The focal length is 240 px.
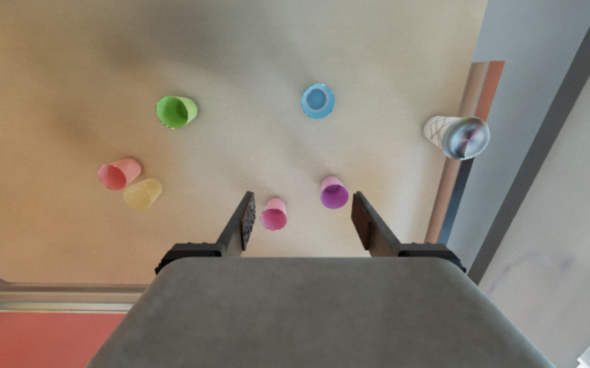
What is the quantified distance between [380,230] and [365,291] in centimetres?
6.3

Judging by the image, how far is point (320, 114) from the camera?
1.861 ft

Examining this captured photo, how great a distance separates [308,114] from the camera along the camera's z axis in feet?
1.799

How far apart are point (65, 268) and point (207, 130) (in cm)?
78.9

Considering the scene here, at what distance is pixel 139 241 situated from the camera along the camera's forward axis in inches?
31.89

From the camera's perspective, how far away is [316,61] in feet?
1.878

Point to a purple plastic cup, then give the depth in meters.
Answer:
[335,199], 0.678 meters

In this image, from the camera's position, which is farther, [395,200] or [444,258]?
[395,200]

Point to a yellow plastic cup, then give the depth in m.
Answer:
(152,189), 0.663 m

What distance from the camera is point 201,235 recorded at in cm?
79.4

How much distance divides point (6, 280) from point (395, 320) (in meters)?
1.436

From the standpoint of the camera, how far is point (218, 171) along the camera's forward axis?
2.286 feet

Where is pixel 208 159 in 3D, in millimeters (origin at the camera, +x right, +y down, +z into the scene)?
(-249, -71, 682)

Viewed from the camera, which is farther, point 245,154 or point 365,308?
point 245,154

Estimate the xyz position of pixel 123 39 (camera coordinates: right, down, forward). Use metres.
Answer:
(-0.410, -0.346, 0.563)

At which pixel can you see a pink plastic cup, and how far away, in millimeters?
(274,221), 709 millimeters

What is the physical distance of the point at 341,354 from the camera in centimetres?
6.8

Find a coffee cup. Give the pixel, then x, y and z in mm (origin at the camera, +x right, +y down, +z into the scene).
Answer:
[437,130], at (335, -127, 556)

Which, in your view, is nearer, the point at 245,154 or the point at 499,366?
the point at 499,366

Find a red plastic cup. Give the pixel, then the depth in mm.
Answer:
[123,175], 686 mm

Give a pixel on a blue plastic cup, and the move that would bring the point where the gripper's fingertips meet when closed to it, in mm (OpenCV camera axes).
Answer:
[315,108], offset (43, -205, 371)

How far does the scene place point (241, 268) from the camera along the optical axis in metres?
0.102

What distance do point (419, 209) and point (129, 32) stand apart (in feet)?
2.980
